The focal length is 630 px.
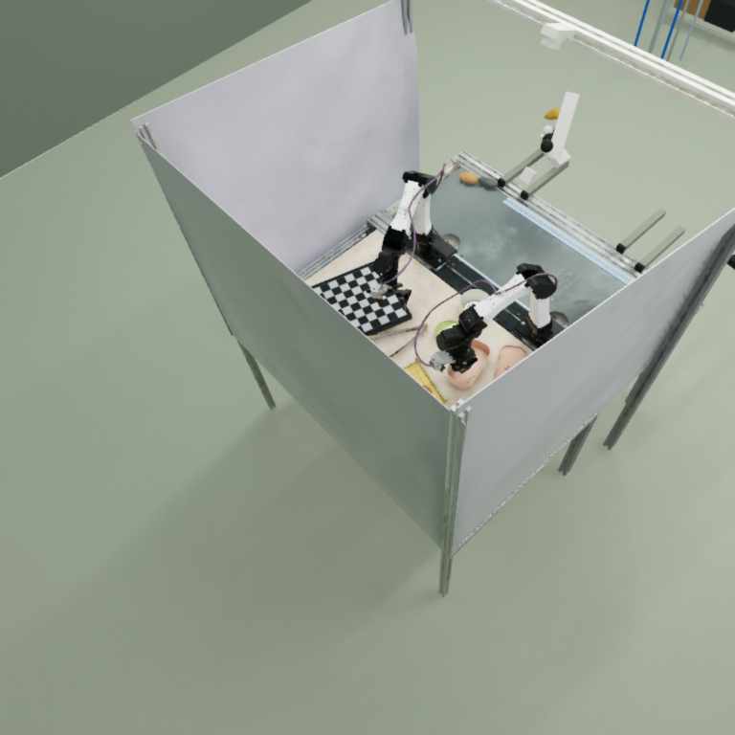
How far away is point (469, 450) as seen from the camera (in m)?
1.395

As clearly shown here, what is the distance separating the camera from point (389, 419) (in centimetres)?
160.1

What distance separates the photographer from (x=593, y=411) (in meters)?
2.182

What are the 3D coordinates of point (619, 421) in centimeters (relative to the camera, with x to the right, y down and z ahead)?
(107.6, 23.1, 270.5)

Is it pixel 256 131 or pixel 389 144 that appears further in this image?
pixel 389 144

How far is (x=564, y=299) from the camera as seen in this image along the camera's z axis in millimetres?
2455

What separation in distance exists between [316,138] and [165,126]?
1.977 ft

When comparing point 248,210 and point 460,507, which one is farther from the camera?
point 248,210

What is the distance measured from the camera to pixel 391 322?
2435 mm

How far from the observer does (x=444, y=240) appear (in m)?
2.633

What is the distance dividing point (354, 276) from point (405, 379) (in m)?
1.323

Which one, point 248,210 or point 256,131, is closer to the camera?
point 256,131

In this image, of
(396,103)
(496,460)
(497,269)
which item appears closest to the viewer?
(496,460)

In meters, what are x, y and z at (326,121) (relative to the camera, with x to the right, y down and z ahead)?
(-0.142, -0.861, 2.214)

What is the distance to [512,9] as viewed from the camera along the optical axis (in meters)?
1.809

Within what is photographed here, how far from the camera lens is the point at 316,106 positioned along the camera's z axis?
7.030ft

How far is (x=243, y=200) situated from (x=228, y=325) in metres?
0.573

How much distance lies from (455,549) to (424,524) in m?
0.124

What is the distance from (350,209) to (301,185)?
0.336 m

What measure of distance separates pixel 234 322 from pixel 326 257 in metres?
0.520

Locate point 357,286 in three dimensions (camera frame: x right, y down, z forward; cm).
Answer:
(-4.0, -32.4, 254.0)

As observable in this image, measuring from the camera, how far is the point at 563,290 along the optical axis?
97.51 inches

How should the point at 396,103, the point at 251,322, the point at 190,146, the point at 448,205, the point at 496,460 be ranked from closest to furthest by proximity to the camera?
the point at 496,460 < the point at 190,146 < the point at 251,322 < the point at 396,103 < the point at 448,205
